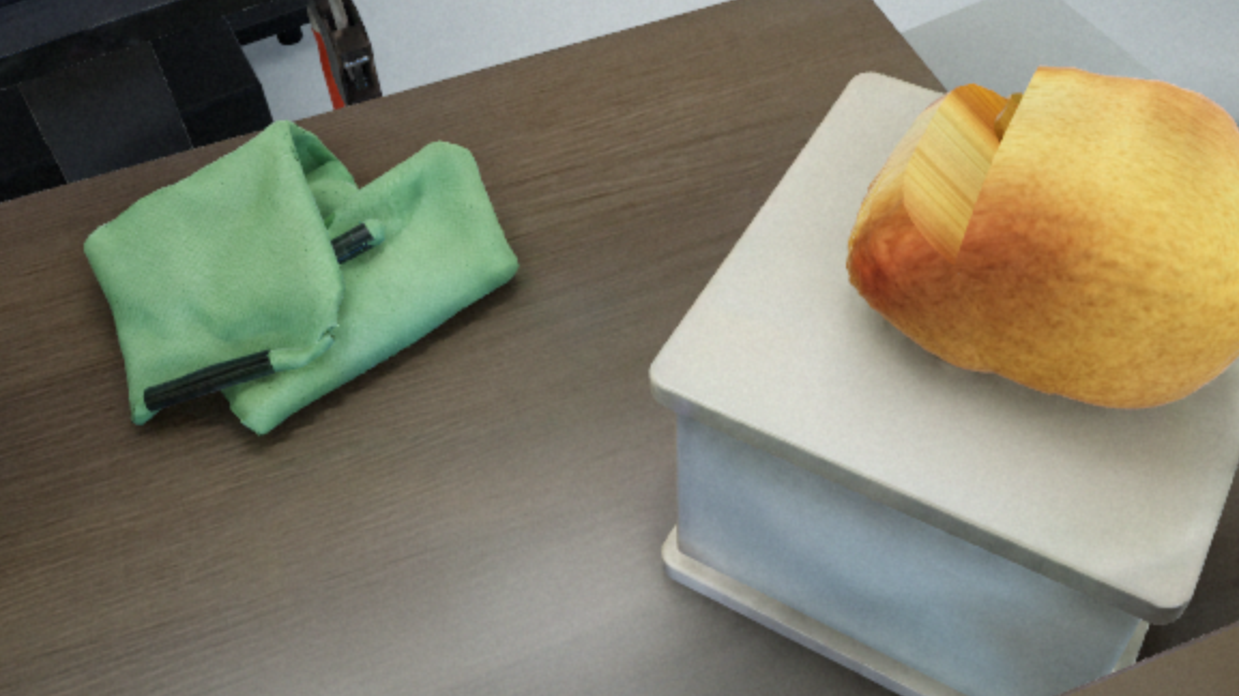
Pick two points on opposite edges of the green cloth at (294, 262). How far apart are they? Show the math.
Real span ≈ 15.6 cm
Edge pixels: (124, 361), (474, 159)
Span in pixels = √((474 − 124)² + (361 − 159)²) = 404 px
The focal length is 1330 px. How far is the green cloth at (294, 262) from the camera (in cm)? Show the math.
Distance from the camera = focal length × real span / span in pixels = 1330 × 15.6 / 404 = 51.4 cm
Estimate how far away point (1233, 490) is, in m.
0.466
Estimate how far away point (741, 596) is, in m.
0.437
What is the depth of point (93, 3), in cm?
66.0
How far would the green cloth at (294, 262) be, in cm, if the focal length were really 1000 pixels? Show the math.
Distance from the camera = focal length × real span / span in pixels = 1000 × 15.6 / 404 = 38.6 cm
